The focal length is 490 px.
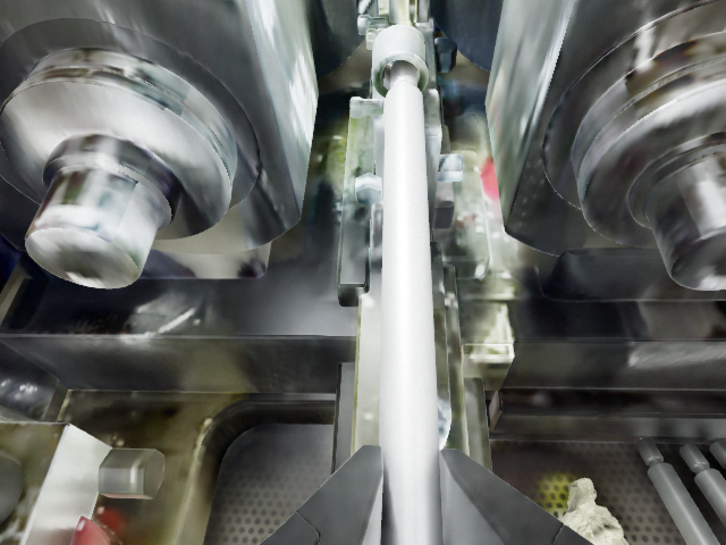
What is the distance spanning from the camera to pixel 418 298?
0.12 m

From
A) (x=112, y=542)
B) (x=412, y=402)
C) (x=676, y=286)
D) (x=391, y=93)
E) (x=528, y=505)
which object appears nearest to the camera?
(x=528, y=505)

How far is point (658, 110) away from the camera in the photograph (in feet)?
0.39

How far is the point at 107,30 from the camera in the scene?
130mm

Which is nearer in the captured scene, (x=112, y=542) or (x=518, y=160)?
(x=518, y=160)

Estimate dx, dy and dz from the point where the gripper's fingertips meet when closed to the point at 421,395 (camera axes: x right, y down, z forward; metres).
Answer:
(0.004, -0.016, 0.001)

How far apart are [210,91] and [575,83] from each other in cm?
10.4

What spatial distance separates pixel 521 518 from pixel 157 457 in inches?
8.02

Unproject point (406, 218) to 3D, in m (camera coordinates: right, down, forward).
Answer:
(0.012, -0.014, 0.133)

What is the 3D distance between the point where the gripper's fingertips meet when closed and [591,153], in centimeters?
9.9

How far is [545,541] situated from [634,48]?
12.0 cm

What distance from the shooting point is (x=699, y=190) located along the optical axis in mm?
123

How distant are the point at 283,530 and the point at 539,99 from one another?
0.13 metres

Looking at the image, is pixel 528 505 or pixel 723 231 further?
pixel 723 231

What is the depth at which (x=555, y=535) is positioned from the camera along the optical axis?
0.218 ft

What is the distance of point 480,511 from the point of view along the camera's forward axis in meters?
0.07

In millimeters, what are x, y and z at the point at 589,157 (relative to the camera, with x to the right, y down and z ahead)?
(63, -32, 139)

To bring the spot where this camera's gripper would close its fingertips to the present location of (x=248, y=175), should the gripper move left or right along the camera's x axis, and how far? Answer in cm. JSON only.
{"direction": "left", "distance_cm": 4.8}

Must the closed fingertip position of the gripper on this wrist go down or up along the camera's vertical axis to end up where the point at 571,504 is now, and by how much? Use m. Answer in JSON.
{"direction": "down", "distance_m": 0.081}

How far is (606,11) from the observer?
4.75 inches

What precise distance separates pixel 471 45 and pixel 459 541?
0.26 metres

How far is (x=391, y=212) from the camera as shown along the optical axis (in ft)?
0.45

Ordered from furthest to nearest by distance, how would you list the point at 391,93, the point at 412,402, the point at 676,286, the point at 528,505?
the point at 676,286 → the point at 391,93 → the point at 412,402 → the point at 528,505

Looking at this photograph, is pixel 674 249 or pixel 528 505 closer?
pixel 528 505

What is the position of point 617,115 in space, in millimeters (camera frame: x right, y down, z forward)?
(68, -42, 132)

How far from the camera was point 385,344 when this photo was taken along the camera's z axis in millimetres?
116

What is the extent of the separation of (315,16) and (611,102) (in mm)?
185
